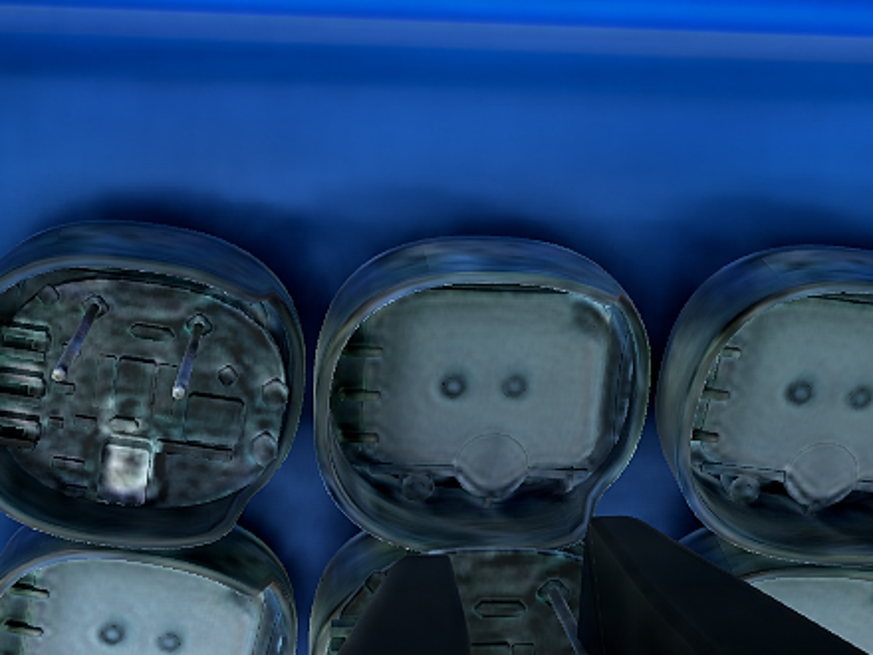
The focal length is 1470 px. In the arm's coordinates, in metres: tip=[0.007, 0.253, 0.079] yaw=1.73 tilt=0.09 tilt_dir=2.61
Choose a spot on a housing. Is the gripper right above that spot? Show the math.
Housing: pixel (467, 393)
Going straight down, the gripper lands at: (444, 377)
Gap right in the picture ≈ 0.002 m
Gap up in the picture ≈ -0.002 m
Picture right, in the arm's axes = (cos(yaw), sin(yaw)) = (cos(1.73), sin(1.73)) = (-0.159, 0.987)
Picture up, in the arm's axes = (-sin(yaw), cos(yaw)) = (-0.987, -0.159)
Move = gap right × picture right + gap up × picture up = 0.002 × (-0.159, 0.987) + (-0.002) × (-0.987, -0.159) = (0.002, 0.002) m
Target = tip + move = (0.007, 0.253) + (0.002, 0.002) = (0.009, 0.255) m
Distance to move = √(0.002² + 0.002²) = 0.003 m
Lined up (within 0.02 m)? 0.003 < 0.02, so yes
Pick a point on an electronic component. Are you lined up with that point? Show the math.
Electronic component: pixel (143, 417)
Going straight down, the gripper lands at: (444, 377)
Gap right in the picture ≈ -0.025 m
Gap up in the picture ≈ -0.003 m
Picture right, in the arm's axes = (cos(yaw), sin(yaw)) = (cos(1.73), sin(1.73)) = (-0.159, 0.987)
Picture up, in the arm's axes = (-sin(yaw), cos(yaw)) = (-0.987, -0.159)
Move = gap right × picture right + gap up × picture up = -0.025 × (-0.159, 0.987) + (-0.003) × (-0.987, -0.159) = (0.007, -0.024) m
Target = tip + move = (0.007, 0.253) + (0.007, -0.024) = (0.014, 0.229) m
Distance to move = √(0.007² + (-0.024)²) = 0.025 m
Lined up (within 0.02 m)? 0.025 ≥ 0.02, so no
